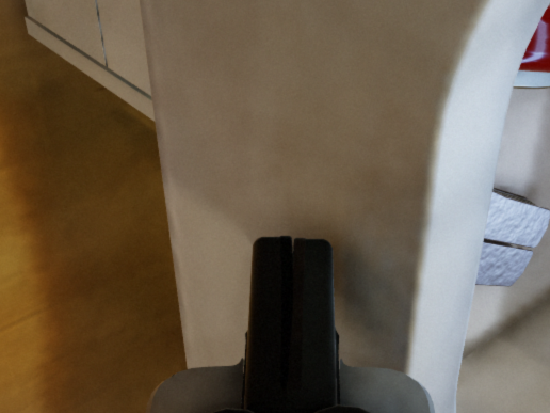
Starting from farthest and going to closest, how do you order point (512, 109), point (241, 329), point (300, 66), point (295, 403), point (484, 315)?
1. point (484, 315)
2. point (512, 109)
3. point (241, 329)
4. point (300, 66)
5. point (295, 403)

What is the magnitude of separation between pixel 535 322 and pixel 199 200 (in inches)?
8.35

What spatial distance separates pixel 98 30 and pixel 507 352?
424mm

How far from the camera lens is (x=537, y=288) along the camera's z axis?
31.2cm

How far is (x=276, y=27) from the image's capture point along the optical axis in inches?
4.40

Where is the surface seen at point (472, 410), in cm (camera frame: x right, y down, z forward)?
(7.7, 7.9, 27.3)

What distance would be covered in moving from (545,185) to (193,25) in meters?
0.185

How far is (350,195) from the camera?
11.2 centimetres

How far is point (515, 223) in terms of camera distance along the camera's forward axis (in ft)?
0.795

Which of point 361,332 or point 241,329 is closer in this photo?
point 361,332

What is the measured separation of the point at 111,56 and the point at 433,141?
0.522 metres

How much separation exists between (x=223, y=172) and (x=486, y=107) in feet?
0.202

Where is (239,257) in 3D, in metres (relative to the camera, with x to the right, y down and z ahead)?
(-0.008, 0.011, 0.151)

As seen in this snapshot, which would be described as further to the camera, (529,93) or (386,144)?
(529,93)

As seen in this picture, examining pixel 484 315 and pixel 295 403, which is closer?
pixel 295 403

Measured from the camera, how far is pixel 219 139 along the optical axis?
0.140 meters

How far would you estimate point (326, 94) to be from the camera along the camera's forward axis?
108mm

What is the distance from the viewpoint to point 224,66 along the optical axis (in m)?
0.128

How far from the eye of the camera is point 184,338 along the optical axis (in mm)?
197

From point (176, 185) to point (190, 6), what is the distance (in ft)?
0.152

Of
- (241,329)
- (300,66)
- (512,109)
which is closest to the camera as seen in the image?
(300,66)

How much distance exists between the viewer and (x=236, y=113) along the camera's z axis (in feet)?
0.430

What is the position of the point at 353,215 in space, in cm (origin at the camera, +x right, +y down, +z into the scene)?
(1.2, 0.1, 11.3)
